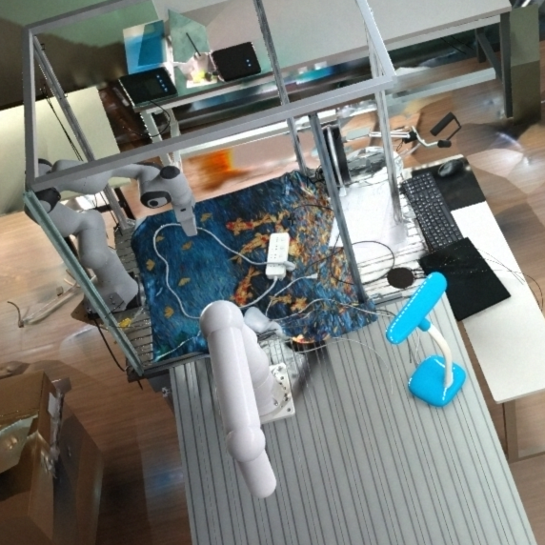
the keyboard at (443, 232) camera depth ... 3.95 m
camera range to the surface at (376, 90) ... 3.00 m
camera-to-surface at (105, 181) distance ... 3.57 m
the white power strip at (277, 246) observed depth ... 4.07 m
